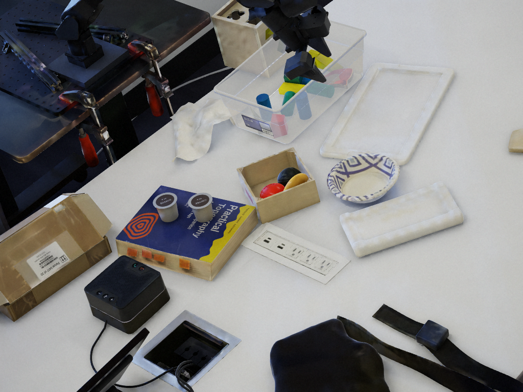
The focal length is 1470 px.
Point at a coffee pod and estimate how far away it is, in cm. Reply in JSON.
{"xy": [167, 204], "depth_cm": 304.1}
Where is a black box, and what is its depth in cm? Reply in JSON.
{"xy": [131, 301], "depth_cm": 287.2}
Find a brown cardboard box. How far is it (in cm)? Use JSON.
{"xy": [71, 227], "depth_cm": 306.7}
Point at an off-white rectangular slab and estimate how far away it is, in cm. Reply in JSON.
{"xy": [379, 109], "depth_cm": 327.6}
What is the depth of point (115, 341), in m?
2.90
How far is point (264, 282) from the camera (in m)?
2.94
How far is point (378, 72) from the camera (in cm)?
338.3
